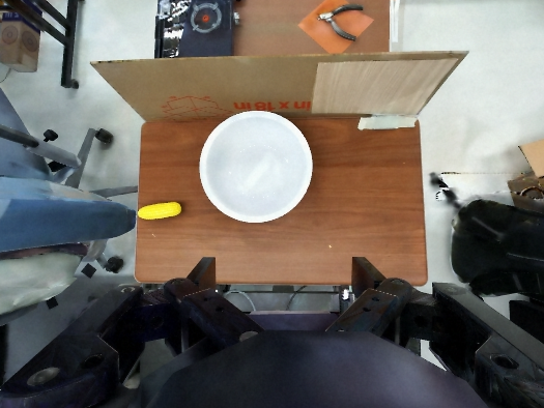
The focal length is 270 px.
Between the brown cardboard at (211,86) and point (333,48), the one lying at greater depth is point (333,48).
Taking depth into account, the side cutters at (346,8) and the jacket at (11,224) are 0.938 meters apart.
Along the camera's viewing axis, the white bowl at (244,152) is 0.571 meters out.
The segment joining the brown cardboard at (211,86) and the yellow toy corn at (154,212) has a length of 0.272 meters.
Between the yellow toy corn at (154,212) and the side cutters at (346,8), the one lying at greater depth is the side cutters.
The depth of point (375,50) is 0.675 meters.
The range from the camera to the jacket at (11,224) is 0.604 meters.
